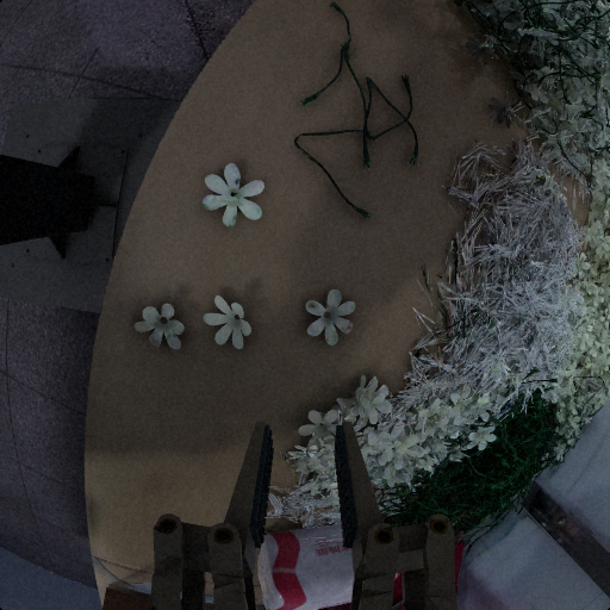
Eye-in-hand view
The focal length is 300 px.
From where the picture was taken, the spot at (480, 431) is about 235 mm away.
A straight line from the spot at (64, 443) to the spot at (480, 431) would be 1516 mm long.
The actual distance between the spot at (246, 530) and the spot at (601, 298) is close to 477 mm.
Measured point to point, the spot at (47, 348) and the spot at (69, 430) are 396 mm apart.
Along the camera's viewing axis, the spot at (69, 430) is 912 mm out.
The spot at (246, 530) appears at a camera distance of 74 mm.
